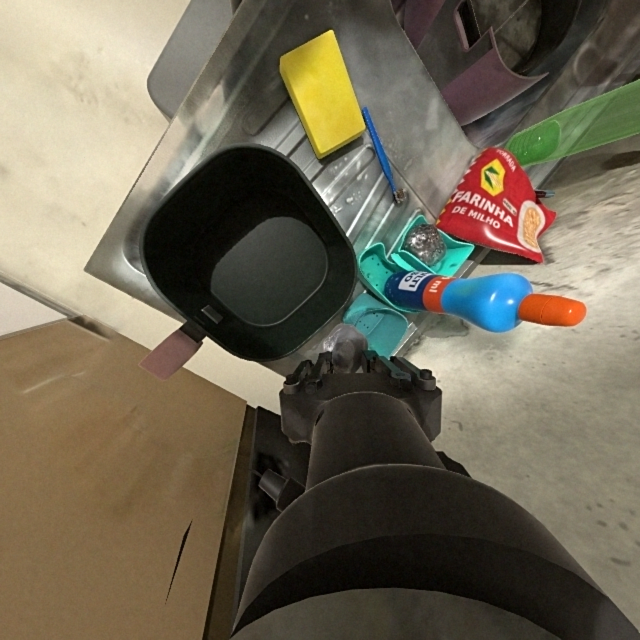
Question: Need depth of the blue cleaner bottle near (491, 298) from the camera. (in metres) Digits only.
Answer: 0.20

Question: From the camera, how far is the black fryer basket near (217, 253), in metres? Digits only.
Answer: 0.33

Question: depth of the small blue brush near (383, 157)
(in metres) Digits only.
Answer: 0.34

Question: If I'm looking through this camera, how far away is the spot at (62, 255), in metres? Digits only.
Answer: 0.92

Question: Less than 0.54 m between the lens and the red food bag near (488, 197)?
Answer: yes

Question: How far is the small blue brush near (383, 157) located from the red food bag near (488, 197), in metres? Digits only.
Answer: 0.20

Question: Which is nearer to the camera, would you say: the spot at (168, 371) or the green soap bottle near (594, 117)?
Answer: spot at (168, 371)

Question: Depth estimate for the spot at (155, 613), please. (in metres) Digits only.
Answer: 0.49

